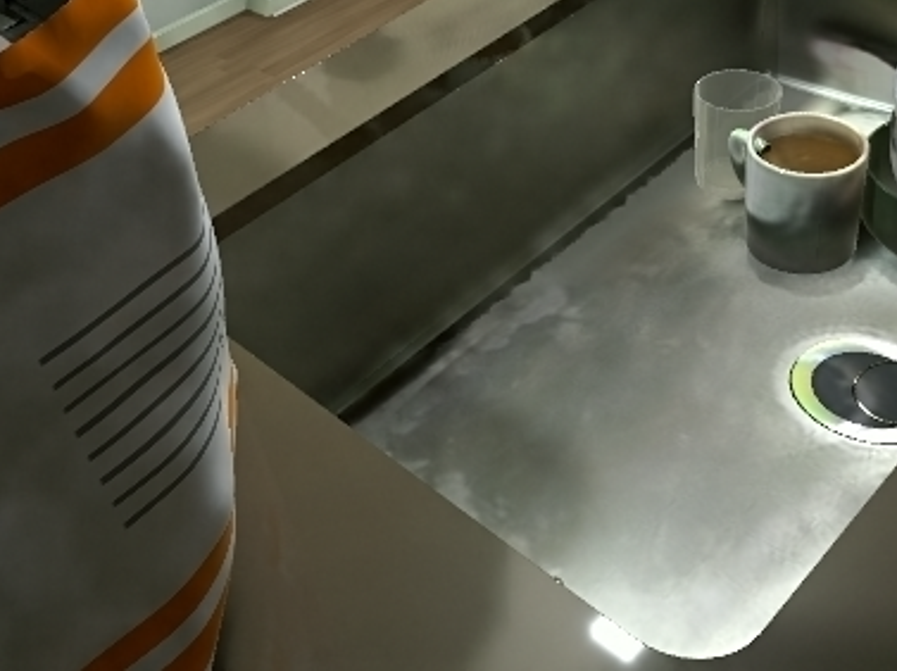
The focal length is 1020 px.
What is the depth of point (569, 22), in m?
0.82
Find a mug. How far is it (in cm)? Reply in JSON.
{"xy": [788, 184], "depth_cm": 77.9}
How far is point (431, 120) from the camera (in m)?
0.75
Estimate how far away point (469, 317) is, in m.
0.85
